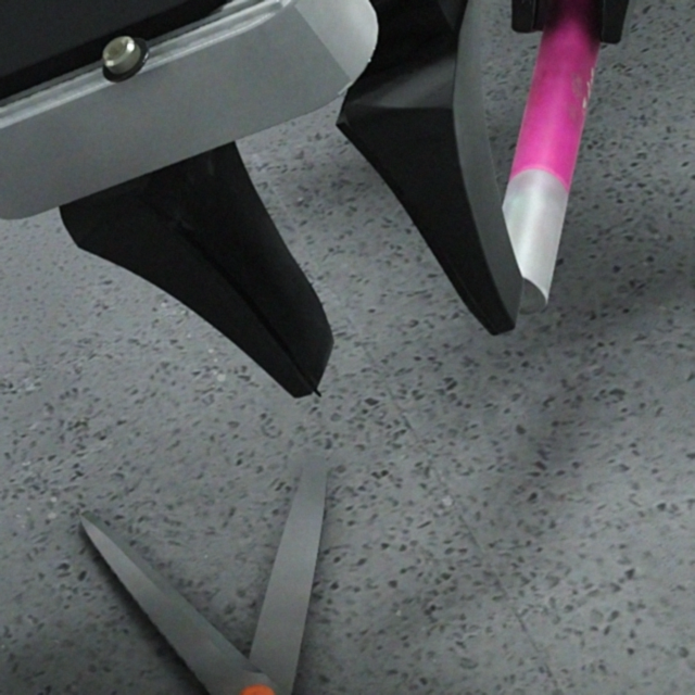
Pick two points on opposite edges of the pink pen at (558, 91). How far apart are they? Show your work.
Actual size ≈ 1.5 cm
Endpoints: (531, 85), (589, 98)
Size in the image = √((589 − 531)² + (98 − 85)²) = 59 px
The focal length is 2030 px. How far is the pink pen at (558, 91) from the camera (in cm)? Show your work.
Depth = focal length × actual size / size in the image = 2030 × 1.5 / 59 = 51.6 cm
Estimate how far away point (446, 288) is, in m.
0.590
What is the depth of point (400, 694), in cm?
50.9
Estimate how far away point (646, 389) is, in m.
0.562
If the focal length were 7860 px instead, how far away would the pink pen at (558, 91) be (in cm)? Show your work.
Depth = focal length × actual size / size in the image = 7860 × 1.5 / 59 = 199.8 cm
